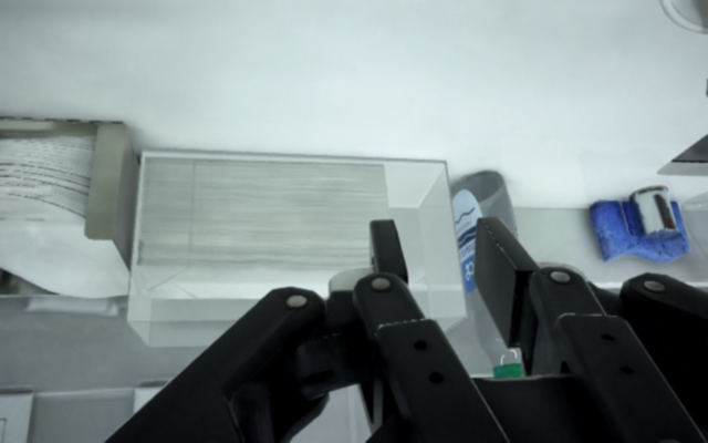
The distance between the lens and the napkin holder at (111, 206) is 46.2 cm.
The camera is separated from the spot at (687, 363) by 12.3 cm.
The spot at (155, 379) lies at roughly 58.6 cm from the camera.
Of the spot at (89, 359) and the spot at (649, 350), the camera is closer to the spot at (649, 350).
